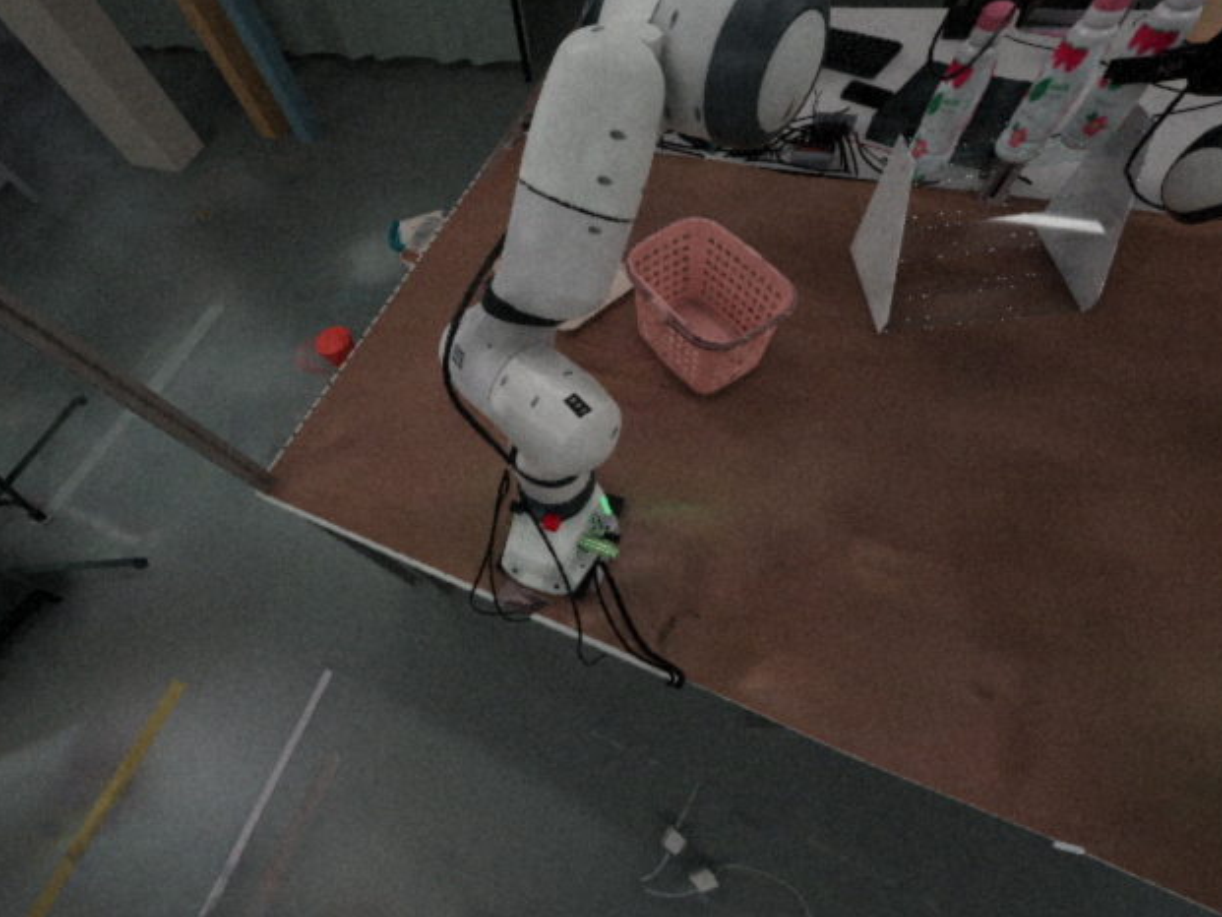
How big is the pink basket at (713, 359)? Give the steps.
True span ≈ 31.4 cm
Edge pixels: (643, 238), (761, 356)
Apparent span = √((761 - 643)² + (356 - 238)²) = 167 px
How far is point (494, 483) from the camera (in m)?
0.95
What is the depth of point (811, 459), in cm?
86.1
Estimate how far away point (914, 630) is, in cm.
73.0
